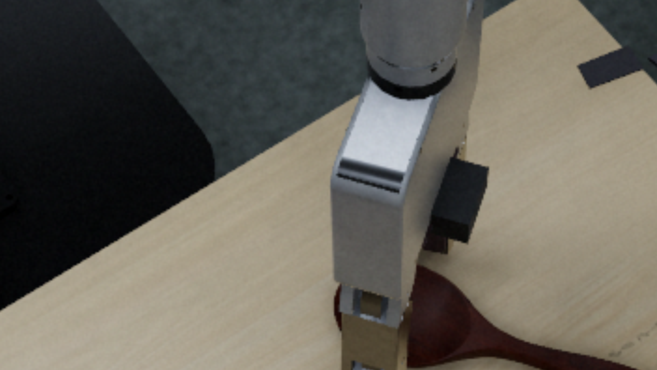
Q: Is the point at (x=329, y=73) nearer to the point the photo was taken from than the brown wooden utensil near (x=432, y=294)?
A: no
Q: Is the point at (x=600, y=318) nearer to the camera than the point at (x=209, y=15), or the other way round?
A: Should be the point at (x=600, y=318).
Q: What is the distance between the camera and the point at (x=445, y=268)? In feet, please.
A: Depth: 4.3 feet.
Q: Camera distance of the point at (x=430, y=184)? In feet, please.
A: Around 3.5 feet.
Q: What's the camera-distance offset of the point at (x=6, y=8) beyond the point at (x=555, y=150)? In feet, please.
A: Estimated 1.7 feet.
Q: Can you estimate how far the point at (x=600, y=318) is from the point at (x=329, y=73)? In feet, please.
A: About 2.9 feet, straight-line.
